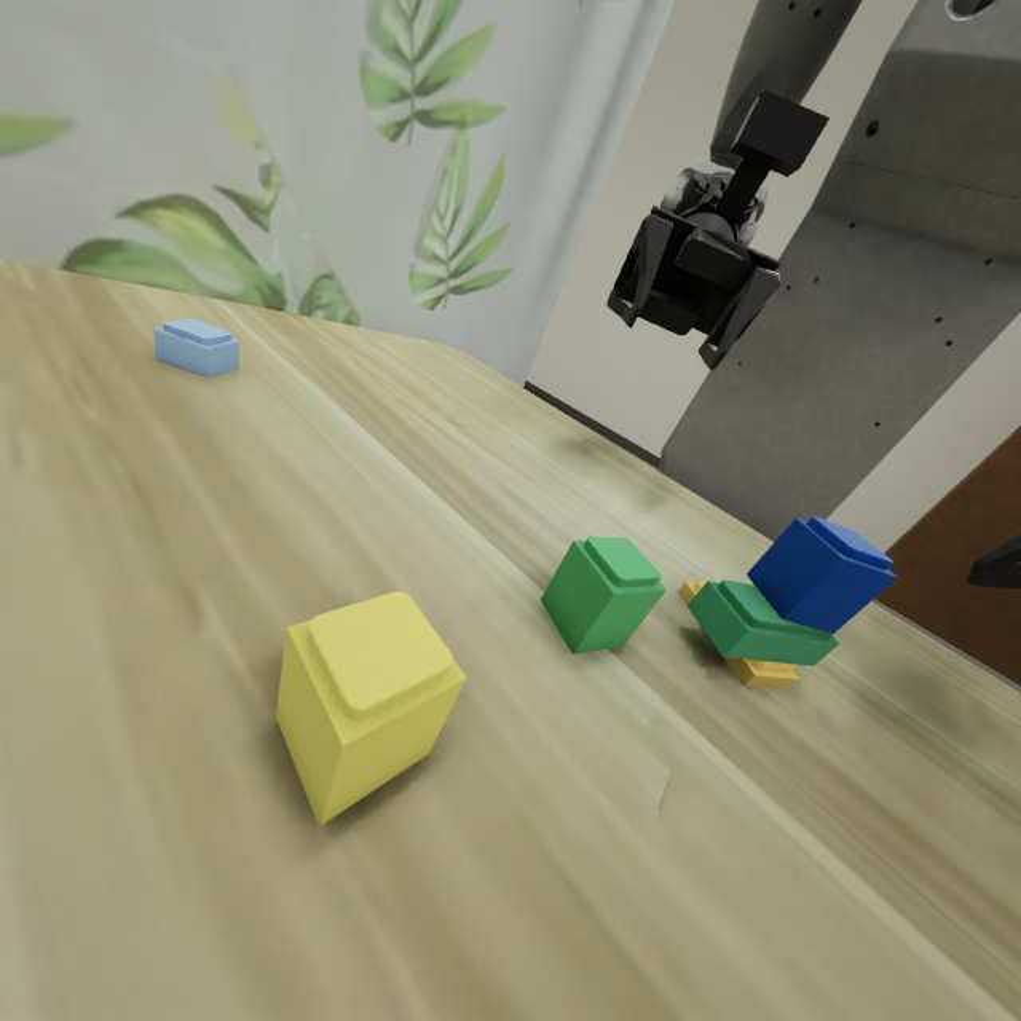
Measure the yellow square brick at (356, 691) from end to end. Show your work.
Actual span ≈ 5.0 cm
Opposite edges: (285, 739), (439, 636)
Apparent span = √((439 − 285)² + (739 − 636)²) = 185 px
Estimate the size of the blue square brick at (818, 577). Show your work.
Actual span ≈ 5.3 cm
Opposite edges: (783, 618), (857, 534)
Apparent span = √((857 − 783)² + (618 − 534)²) = 112 px
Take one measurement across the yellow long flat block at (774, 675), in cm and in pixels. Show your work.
Actual span ≈ 3.5 cm
Opposite edges: (732, 671), (799, 678)
Apparent span = √((799 − 732)² + (678 − 671)²) = 67 px
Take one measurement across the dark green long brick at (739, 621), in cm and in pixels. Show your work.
Actual span ≈ 7.1 cm
Opposite edges: (696, 595), (813, 666)
Apparent span = √((813 − 696)² + (666 − 595)²) = 137 px
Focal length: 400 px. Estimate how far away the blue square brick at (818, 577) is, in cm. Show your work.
Depth = focal length × actual span ÷ apparent span = 400 × 5.3 ÷ 112 = 18.9 cm
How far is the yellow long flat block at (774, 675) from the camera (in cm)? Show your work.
Depth = focal length × actual span ÷ apparent span = 400 × 3.5 ÷ 67 = 20.9 cm
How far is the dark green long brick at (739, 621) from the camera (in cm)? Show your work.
Depth = focal length × actual span ÷ apparent span = 400 × 7.1 ÷ 137 = 20.7 cm
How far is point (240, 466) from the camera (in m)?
0.197
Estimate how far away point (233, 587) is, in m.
0.141
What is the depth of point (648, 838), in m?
0.123
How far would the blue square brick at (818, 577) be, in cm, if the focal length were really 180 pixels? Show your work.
Depth = focal length × actual span ÷ apparent span = 180 × 5.3 ÷ 112 = 8.5 cm
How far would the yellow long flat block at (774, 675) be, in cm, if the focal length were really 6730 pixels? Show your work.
Depth = focal length × actual span ÷ apparent span = 6730 × 3.5 ÷ 67 = 351.6 cm
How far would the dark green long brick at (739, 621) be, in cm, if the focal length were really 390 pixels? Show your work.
Depth = focal length × actual span ÷ apparent span = 390 × 7.1 ÷ 137 = 20.2 cm
